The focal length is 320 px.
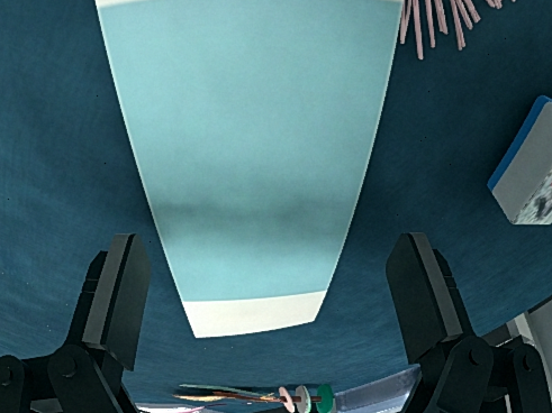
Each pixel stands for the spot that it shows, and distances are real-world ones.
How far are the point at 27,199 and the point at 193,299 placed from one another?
0.085m

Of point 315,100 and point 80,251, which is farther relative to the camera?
point 80,251

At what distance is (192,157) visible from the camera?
88 mm

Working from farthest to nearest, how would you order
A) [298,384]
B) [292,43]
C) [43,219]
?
1. [298,384]
2. [43,219]
3. [292,43]

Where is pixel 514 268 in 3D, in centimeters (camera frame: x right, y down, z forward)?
(16.3, 4.2, 17.5)

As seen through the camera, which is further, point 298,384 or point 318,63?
point 298,384

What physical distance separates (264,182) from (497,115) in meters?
0.081

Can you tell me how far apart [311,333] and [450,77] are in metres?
0.178

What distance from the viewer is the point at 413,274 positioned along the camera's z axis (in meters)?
0.089

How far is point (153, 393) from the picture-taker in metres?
0.371

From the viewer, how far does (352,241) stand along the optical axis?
0.129m

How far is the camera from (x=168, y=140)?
0.083 metres

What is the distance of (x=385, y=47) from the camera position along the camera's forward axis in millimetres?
67

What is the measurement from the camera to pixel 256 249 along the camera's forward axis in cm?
11.9

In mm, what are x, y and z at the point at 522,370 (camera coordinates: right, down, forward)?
(66, 43, 60)

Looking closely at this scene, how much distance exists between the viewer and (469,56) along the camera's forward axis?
0.237ft

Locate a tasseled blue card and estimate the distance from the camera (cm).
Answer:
[191,17], 5.9 cm

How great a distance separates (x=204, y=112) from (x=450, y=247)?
0.426 ft
